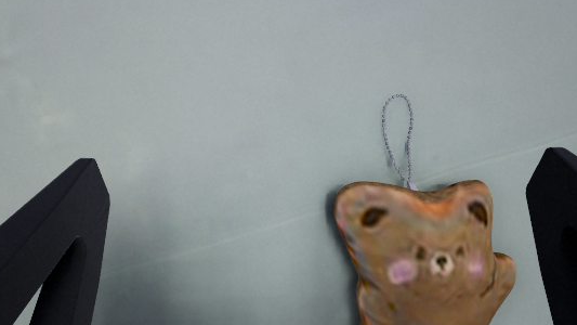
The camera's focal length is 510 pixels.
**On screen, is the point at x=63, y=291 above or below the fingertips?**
below

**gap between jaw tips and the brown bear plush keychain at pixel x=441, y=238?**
about 5.3 inches

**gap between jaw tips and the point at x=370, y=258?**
about 5.2 inches

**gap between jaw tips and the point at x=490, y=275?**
about 6.4 inches

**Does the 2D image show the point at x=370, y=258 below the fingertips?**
yes

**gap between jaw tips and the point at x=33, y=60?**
about 7.6 inches

